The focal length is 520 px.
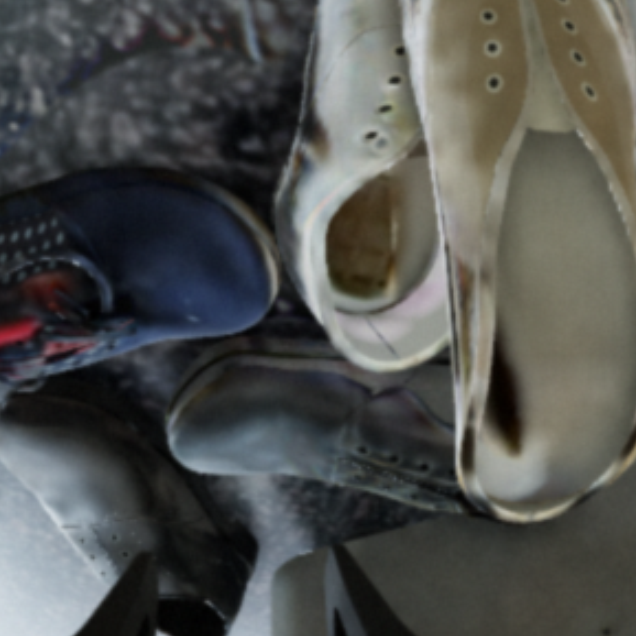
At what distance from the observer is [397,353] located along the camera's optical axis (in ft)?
0.75

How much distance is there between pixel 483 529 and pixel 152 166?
28.5cm

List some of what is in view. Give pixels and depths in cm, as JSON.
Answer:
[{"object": "beige shoe", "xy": [553, 150], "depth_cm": 16.7}, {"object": "blue sneaker", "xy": [150, 234], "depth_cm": 21.5}]

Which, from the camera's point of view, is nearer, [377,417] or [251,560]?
[377,417]

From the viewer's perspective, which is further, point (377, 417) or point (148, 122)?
point (377, 417)

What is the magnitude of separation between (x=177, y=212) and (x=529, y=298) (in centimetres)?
14.7

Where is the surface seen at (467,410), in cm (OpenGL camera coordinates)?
(4.6, -2.7, -15.0)

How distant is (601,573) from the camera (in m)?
0.25

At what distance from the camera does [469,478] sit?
155 mm

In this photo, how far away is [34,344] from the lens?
8.15 inches

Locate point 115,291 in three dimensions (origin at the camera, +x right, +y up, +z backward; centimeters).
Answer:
(-9.0, 1.3, -21.8)

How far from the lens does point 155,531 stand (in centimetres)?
29.5

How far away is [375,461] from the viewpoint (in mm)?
252

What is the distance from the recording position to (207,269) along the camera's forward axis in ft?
0.72

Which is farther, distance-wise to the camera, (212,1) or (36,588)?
(36,588)

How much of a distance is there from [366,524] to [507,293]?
0.30 meters

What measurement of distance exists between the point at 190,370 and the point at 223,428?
1.76 inches

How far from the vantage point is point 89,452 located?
272mm
